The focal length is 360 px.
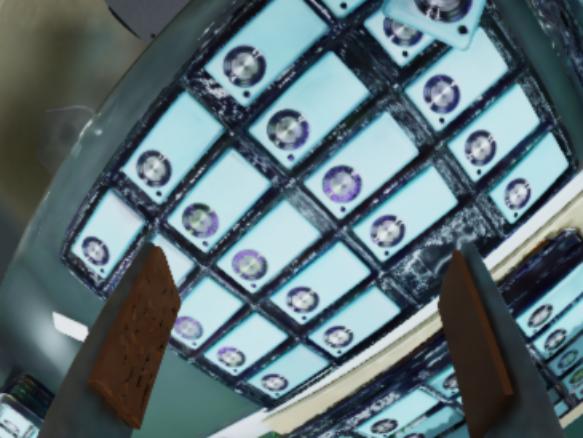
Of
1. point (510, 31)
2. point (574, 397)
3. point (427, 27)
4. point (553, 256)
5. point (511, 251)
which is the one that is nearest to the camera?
point (427, 27)

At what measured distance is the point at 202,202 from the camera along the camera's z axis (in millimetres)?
348

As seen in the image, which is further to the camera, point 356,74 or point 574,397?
point 574,397

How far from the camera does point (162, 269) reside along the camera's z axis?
0.103m

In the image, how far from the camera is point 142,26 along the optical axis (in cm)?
62.2

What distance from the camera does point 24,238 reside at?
0.383 meters

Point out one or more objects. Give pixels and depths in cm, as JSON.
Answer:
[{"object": "black tray", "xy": [384, 82], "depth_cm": 30.0}, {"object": "light cyan smartphone", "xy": [249, 74], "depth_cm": 30.0}]

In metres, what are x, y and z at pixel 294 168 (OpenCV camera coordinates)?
(0.003, -0.048, 0.342)

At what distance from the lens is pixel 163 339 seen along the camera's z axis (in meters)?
0.100

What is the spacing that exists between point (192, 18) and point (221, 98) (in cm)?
8.4

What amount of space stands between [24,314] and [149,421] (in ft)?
0.895

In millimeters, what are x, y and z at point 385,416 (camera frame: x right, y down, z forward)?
(117, 257, 403)

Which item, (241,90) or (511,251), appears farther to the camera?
(511,251)

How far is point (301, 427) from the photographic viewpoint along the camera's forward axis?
0.482m

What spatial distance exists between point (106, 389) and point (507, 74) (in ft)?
1.293

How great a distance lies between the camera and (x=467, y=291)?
0.081 metres

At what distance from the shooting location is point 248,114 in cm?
31.5

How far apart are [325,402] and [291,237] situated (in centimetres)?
26.3
